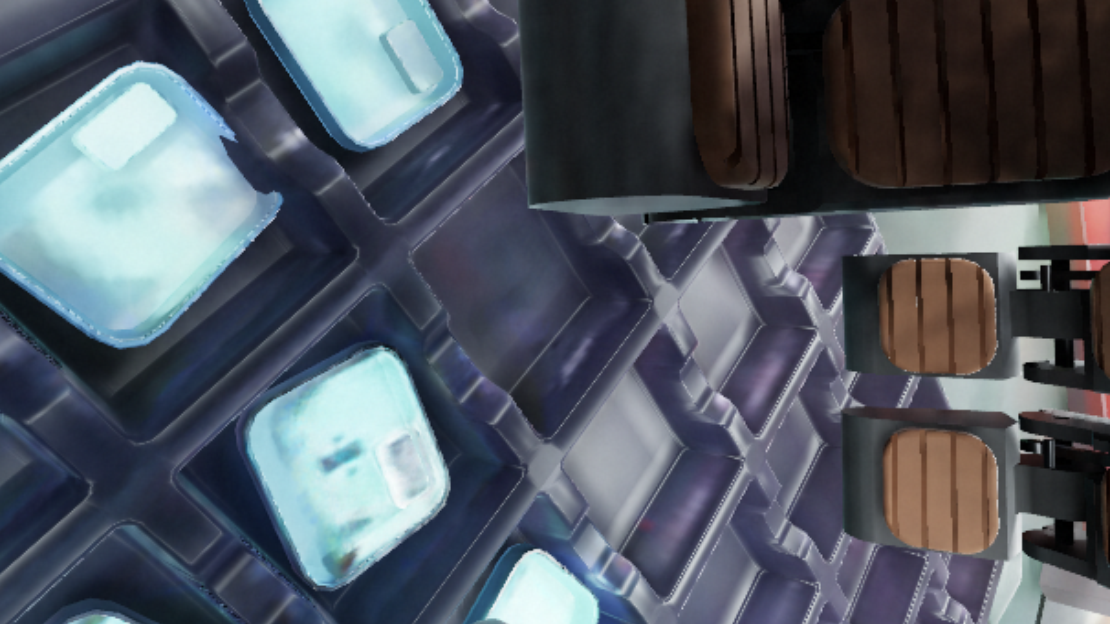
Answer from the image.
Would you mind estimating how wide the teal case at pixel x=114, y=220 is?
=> 45 mm
